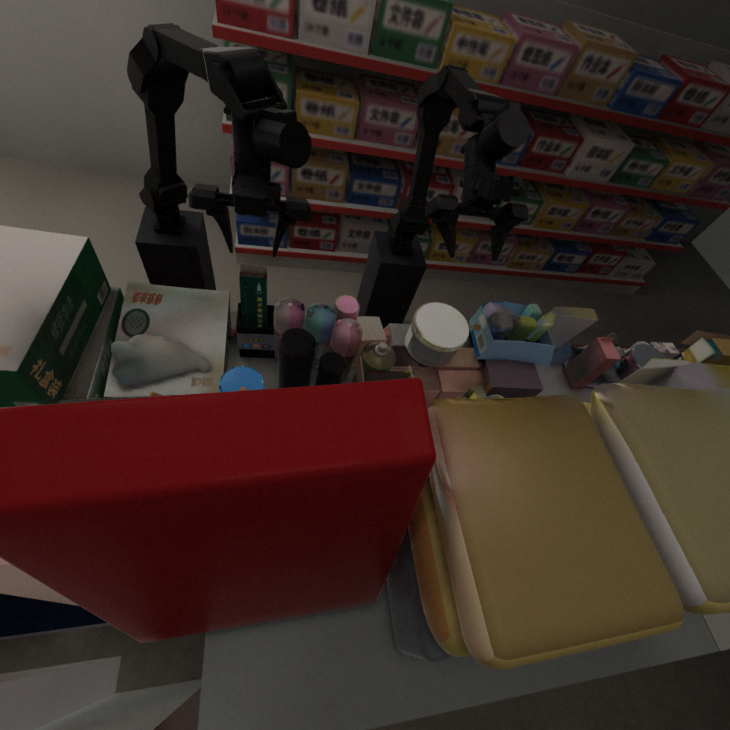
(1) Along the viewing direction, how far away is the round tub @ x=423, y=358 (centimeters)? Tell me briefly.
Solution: Depth: 80.4 centimetres.
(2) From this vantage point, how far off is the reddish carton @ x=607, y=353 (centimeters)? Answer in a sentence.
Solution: It's roughly 85.9 centimetres from the lens.
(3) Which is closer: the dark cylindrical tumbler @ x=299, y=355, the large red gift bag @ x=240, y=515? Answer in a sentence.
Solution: The nearer one is the large red gift bag.
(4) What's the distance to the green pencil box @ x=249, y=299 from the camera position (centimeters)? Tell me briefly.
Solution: Roughly 75.4 centimetres.
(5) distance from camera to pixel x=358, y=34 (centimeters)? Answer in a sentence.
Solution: I'd say 186.0 centimetres.
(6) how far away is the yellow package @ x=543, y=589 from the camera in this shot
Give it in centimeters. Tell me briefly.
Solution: Approximately 36.2 centimetres.
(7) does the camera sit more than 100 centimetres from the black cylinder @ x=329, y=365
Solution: no
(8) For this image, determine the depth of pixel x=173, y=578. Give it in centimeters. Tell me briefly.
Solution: Looks like 42.6 centimetres.
